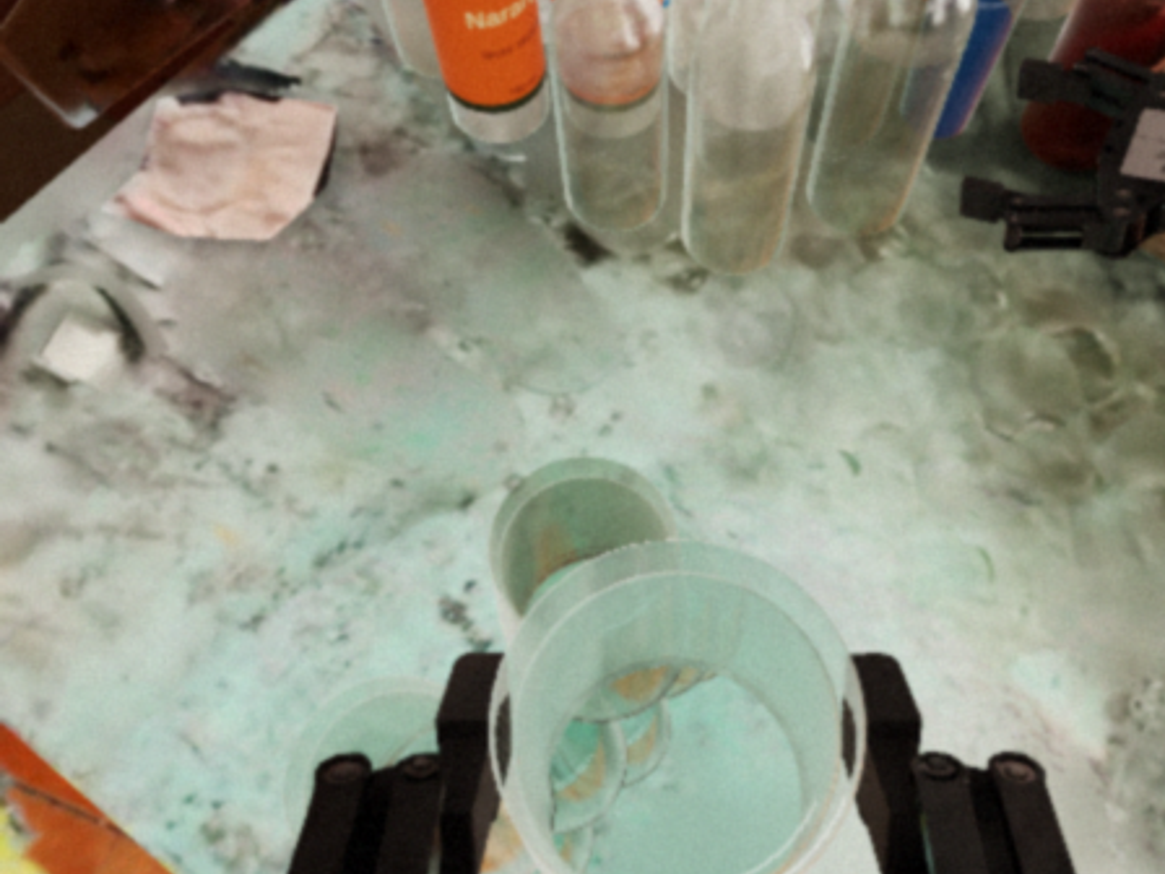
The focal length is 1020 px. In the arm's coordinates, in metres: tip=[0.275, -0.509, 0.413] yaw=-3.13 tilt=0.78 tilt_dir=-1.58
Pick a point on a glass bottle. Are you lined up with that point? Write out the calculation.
Glass bottle: pixel (755, 94)
Going straight down, the gripper lands at: (658, 839)
Gap right in the image ~ 0.051 m
Gap up in the image ~ 0.362 m
Image right, in the arm's axes = (cos(yaw), sin(yaw)) = (cos(-3.13), sin(-3.13)) = (-1.000, -0.012)
Image up, in the arm's axes = (-sin(yaw), cos(yaw)) = (0.012, -1.000)
Move = gap right * image right + gap up * image up = 0.051 * (-1.000, -0.012) + 0.362 * (0.012, -1.000) = (-0.047, -0.363) m
Goal = tip + move = (0.275, -0.509) + (-0.047, -0.363) = (0.228, -0.872) m
Length of the move = sqrt((-0.047)**2 + (-0.363)**2) = 0.366 m
Lined up (within 0.02 m)? 0.366 >= 0.02, so no
